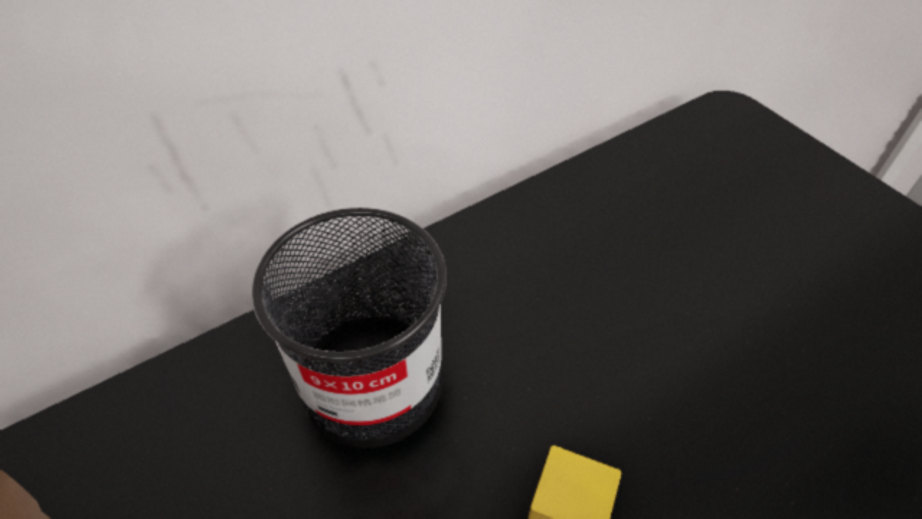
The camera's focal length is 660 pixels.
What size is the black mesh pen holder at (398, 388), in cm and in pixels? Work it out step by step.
Actual size ~ 12.6 cm
Edges: (314, 216), (421, 424)
Apparent size = sqrt((421 - 314)**2 + (424 - 216)**2) = 234 px
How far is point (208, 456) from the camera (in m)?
0.35
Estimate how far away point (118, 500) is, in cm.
33.8
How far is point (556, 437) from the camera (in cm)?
36.0
